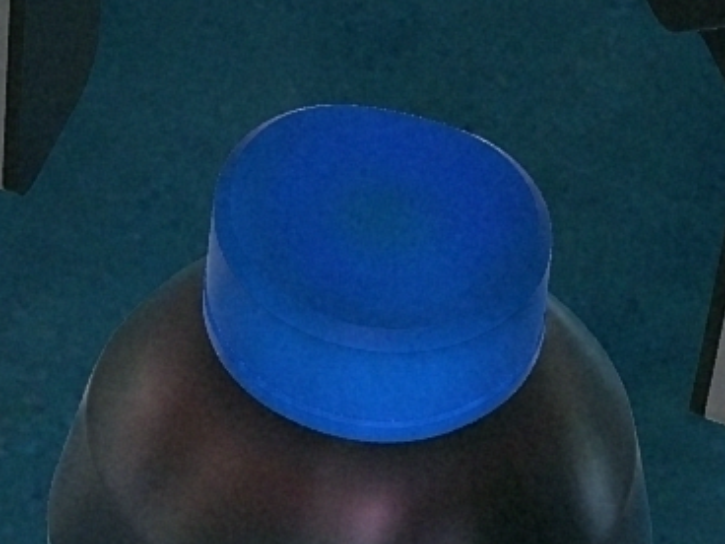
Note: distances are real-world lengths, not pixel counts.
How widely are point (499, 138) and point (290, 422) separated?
20.8cm

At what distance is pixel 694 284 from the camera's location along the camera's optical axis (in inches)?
29.91

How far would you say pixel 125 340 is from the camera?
59.2 cm

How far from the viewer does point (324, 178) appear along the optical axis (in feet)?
1.860

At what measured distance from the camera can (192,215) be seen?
29.95 inches

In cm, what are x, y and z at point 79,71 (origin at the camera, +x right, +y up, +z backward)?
(-2.8, 2.0, -57.5)

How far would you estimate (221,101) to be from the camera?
775mm

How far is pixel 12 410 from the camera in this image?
2.415 ft

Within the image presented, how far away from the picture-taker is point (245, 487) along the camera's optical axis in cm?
57.3

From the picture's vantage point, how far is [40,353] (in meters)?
0.743

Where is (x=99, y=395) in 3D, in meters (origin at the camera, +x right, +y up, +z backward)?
(-0.027, -0.013, -0.590)

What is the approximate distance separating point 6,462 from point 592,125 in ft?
0.327

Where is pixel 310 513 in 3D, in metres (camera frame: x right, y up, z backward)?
(-0.005, -0.024, -0.572)

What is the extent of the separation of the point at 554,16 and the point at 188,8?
5.0 cm

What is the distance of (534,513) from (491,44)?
215 millimetres

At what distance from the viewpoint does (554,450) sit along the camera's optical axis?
580 millimetres
